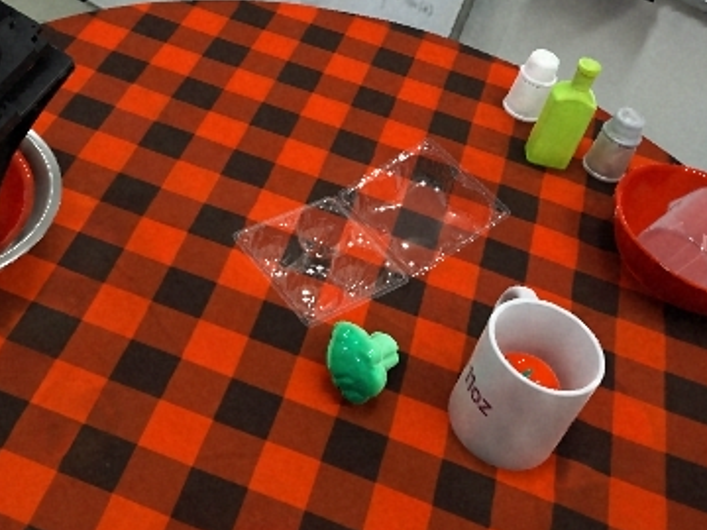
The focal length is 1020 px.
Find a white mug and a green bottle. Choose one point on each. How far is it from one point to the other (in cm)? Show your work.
White mug: pixel (501, 403), depth ≈ 69.9 cm
Green bottle: pixel (558, 128), depth ≈ 98.1 cm
Difference across the image ≈ 22.4 cm
Depth difference = 98.1 - 69.9 = 28.2 cm
Straight-line distance = √(difference across the image² + depth difference²) = √(22.4² + 28.2²) = 36.0 cm
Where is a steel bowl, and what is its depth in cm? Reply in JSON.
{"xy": [50, 181], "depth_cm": 77.0}
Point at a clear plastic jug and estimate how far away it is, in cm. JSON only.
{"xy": [702, 240], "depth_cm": 85.5}
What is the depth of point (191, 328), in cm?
78.3
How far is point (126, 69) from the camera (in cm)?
101.5
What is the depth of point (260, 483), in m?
0.692
